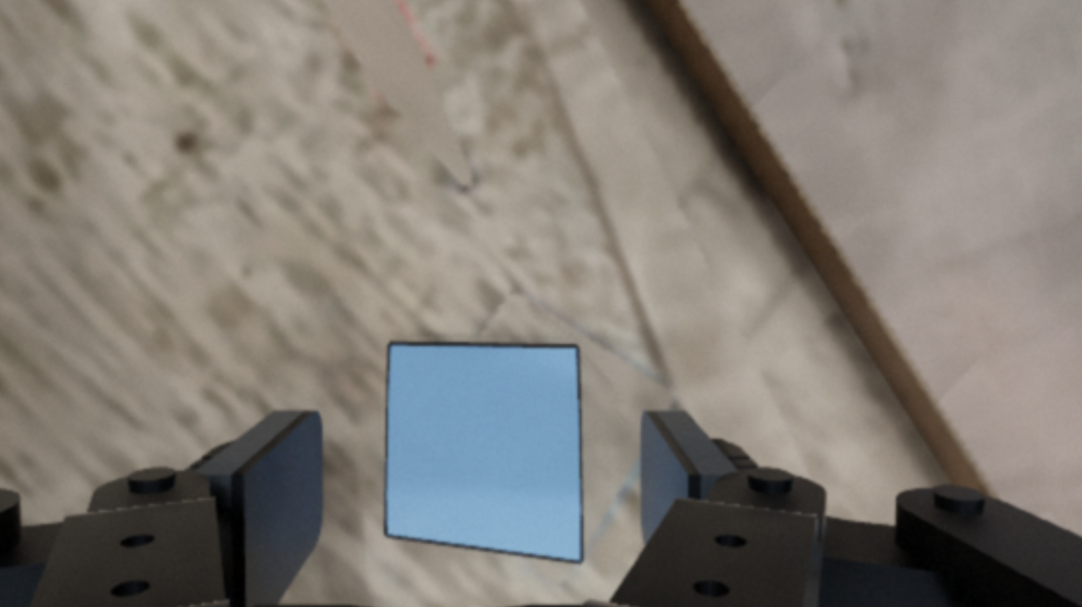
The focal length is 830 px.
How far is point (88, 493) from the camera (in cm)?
15.8
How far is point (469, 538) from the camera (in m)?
0.15
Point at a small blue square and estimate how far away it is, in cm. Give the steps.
Position in the image: (473, 406)
Edge pixels: (483, 551), (486, 342)
Apparent size = sqrt((486 - 483)^2 + (551 - 342)^2) = 209 px
Real size: about 3.9 cm
Depth = focal length * real size / apparent size = 830 * 3.9 / 209 = 15.5 cm
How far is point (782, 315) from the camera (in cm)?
15.5
